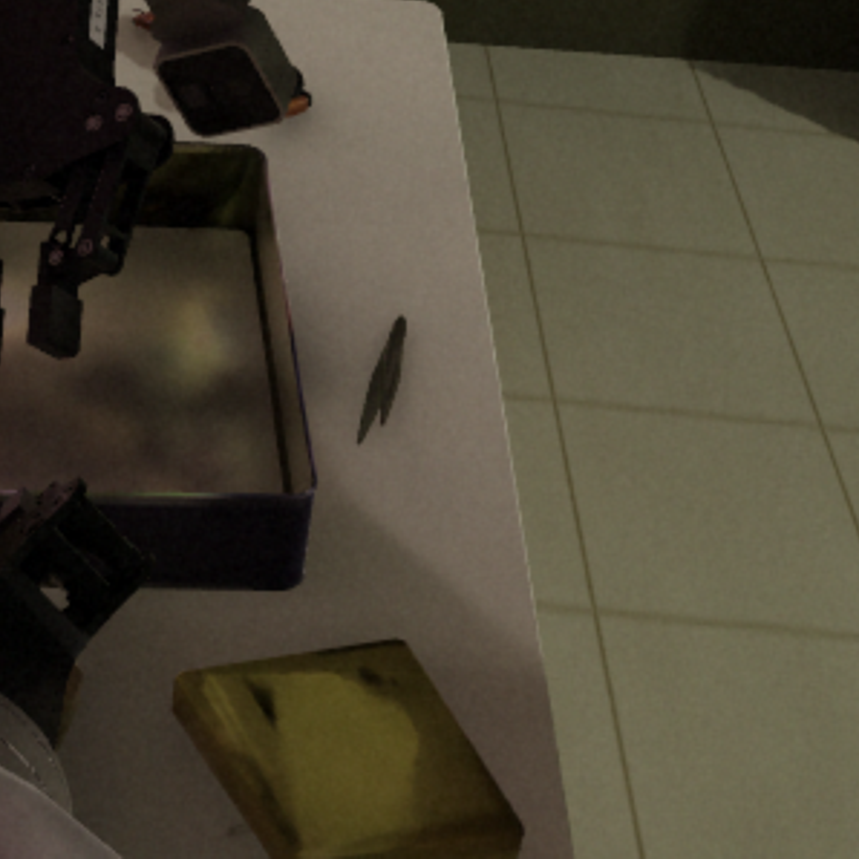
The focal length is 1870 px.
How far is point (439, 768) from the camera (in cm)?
59.9
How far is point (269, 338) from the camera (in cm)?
79.6
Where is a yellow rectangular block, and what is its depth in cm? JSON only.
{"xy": [373, 791], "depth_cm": 58.7}
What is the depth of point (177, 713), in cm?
61.9
